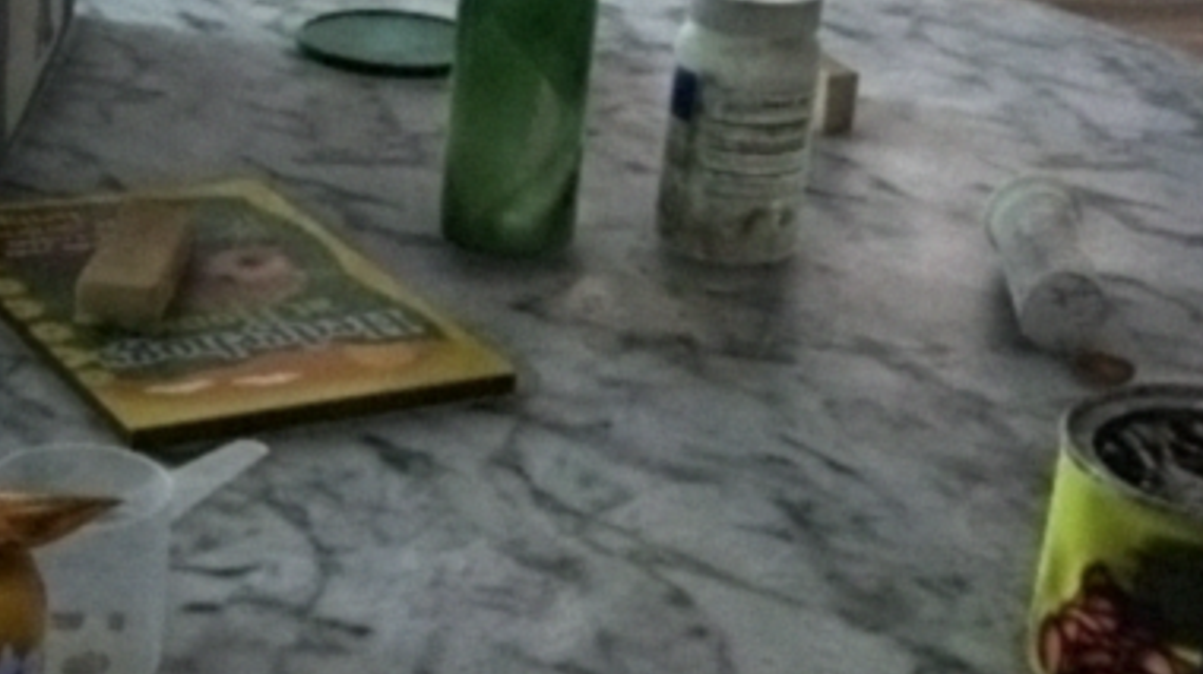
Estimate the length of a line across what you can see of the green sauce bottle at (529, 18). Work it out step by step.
Physical size ≈ 4.8 cm
Edge pixels: (455, 12), (597, 25)
Apparent size = √((597 − 455)² + (25 − 12)²) = 143 px
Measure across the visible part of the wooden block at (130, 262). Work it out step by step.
Physical size ≈ 2.8 cm
Edge pixels: (98, 246), (177, 285)
Apparent size = √((177 − 98)² + (285 − 246)²) = 88 px
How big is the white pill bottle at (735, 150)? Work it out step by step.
Physical size ≈ 8.0 cm
Edge pixels: (722, 262), (750, 38)
Apparent size = √((750 − 722)² + (262 − 38)²) = 226 px
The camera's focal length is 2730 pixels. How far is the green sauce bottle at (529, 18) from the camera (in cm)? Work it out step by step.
Depth = focal length × physical size ÷ apparent size = 2730 × 4.8 ÷ 143 = 91.6 cm
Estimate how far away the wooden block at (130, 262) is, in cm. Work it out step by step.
Depth = focal length × physical size ÷ apparent size = 2730 × 2.8 ÷ 88 = 86.9 cm
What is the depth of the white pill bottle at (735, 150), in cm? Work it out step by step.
Depth = focal length × physical size ÷ apparent size = 2730 × 8.0 ÷ 226 = 96.6 cm
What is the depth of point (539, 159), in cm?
93.4
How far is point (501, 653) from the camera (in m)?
0.691
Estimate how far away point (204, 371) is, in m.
0.824
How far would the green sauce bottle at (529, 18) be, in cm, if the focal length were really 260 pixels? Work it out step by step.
Depth = focal length × physical size ÷ apparent size = 260 × 4.8 ÷ 143 = 8.7 cm
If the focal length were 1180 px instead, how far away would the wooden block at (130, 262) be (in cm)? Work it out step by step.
Depth = focal length × physical size ÷ apparent size = 1180 × 2.8 ÷ 88 = 37.5 cm
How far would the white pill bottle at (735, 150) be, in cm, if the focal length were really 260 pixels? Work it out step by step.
Depth = focal length × physical size ÷ apparent size = 260 × 8.0 ÷ 226 = 9.2 cm
